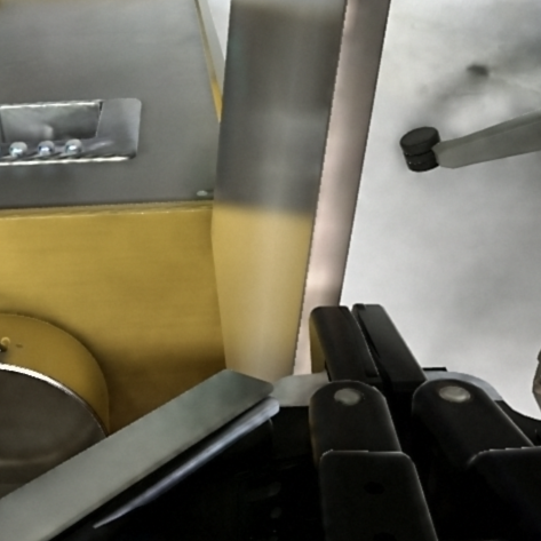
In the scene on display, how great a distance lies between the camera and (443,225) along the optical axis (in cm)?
133.3

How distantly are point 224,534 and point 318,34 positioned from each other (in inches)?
4.26

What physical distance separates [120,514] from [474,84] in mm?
1205

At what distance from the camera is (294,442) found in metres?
0.124

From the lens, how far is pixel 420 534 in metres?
0.090

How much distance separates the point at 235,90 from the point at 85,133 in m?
0.306

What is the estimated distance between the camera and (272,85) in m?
0.240

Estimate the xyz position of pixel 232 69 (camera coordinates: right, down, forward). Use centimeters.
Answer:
(-1.7, -9.1, 35.9)

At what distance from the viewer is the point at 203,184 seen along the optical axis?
1.581ft

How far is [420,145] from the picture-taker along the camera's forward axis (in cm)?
119.3

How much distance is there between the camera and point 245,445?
0.376ft

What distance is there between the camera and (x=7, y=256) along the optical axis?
0.438m

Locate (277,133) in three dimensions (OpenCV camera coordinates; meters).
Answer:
(0.002, -0.039, 0.228)

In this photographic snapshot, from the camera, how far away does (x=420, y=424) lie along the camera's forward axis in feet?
0.414

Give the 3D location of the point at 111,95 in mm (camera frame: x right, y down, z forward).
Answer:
(-128, -141, 635)
